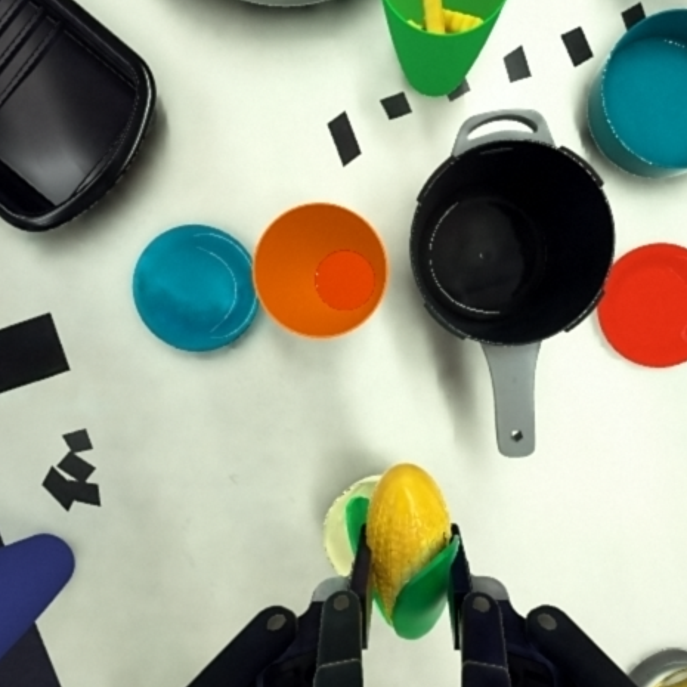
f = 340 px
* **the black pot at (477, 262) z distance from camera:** 243 millimetres
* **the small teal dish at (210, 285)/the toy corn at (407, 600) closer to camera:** The toy corn
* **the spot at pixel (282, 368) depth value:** 294 millimetres
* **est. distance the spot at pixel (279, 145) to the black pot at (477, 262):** 184 millimetres
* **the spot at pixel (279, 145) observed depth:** 271 millimetres
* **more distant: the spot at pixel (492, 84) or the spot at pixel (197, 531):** The spot at pixel (197, 531)
